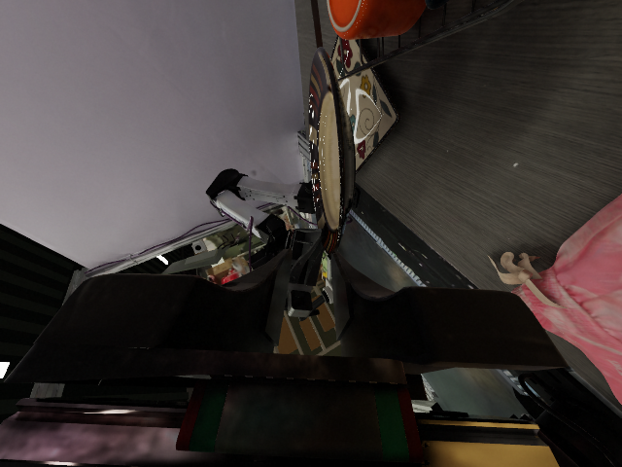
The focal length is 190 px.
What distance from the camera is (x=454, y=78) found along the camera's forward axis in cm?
23.7

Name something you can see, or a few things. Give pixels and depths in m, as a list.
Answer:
- black wire dish rack (507, 5): 0.106 m
- round plate (331, 140): 0.242 m

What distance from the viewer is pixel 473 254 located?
305mm

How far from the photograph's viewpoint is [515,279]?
0.22m

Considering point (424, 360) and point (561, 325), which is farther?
point (561, 325)

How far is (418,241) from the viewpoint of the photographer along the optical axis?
0.40 m

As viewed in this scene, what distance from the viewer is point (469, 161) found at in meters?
0.26

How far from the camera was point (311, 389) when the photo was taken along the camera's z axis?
26mm

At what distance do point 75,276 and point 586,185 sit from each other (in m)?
1.29

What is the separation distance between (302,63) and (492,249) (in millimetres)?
631

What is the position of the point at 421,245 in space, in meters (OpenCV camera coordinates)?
(0.233, 0.026, 0.399)

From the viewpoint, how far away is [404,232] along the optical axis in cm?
42.8

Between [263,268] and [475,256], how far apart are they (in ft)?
1.16

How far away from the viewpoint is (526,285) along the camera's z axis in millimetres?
223

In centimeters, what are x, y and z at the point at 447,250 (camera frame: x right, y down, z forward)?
(25.1, 3.1, 34.7)

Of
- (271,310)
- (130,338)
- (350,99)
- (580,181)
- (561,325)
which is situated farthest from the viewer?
(350,99)

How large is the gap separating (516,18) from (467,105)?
7.2 cm

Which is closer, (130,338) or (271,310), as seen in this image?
(130,338)
